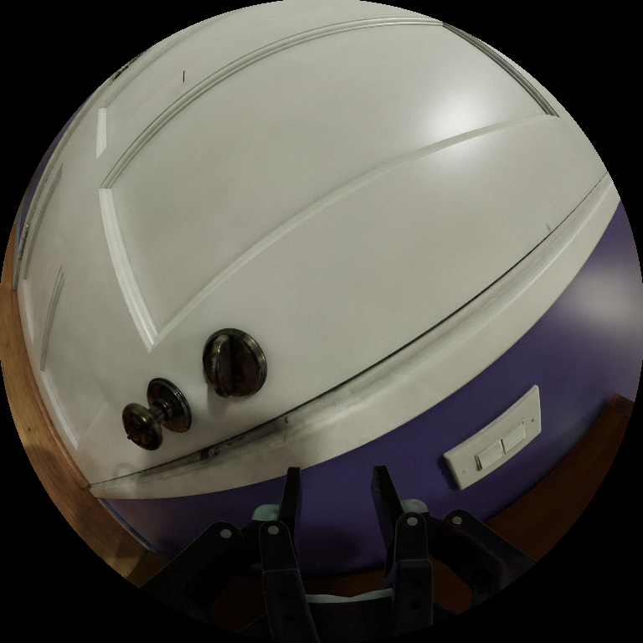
I need the distance between the fingertips and the light switch seen at 475,444. In m, please. Number only.
0.159

Give the fingertip-relative position of the spot at 433,271, gripper frame. In m, please.
right 0.077 / up 0.120 / forward 0.061

What offset, measured in the gripper's frame, separates the fingertips from the spot at 300,403 in m?
left 0.027 / up 0.011 / forward 0.076

Which way must you shift to be aligned with the spot at 357,535: left or right?
right

Estimate how much forward motion is left before the fingertips come level with the spot at 357,535. In m, please. Number only.
0.078

